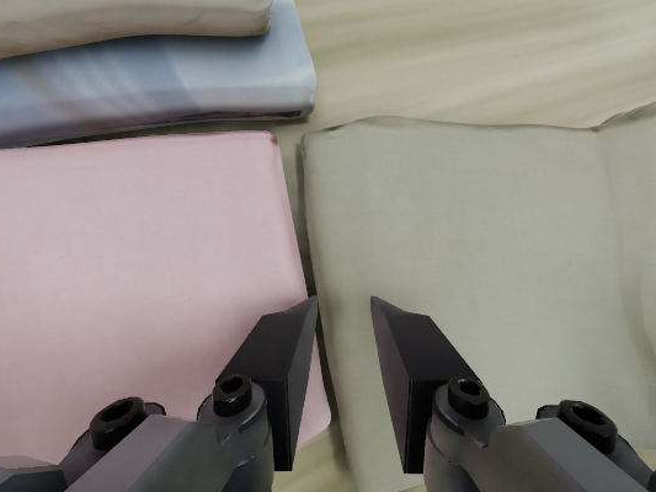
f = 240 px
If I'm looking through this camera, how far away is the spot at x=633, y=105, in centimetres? 19.3
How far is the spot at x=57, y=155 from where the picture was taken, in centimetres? 10.6
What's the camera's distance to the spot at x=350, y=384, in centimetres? 12.2
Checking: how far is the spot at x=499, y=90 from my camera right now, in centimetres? 17.5
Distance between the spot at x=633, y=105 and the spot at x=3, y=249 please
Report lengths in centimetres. 41.3
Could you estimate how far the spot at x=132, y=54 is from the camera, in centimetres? 9.9
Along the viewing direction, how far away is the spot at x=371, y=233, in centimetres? 13.0
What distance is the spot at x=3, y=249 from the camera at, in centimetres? 10.1
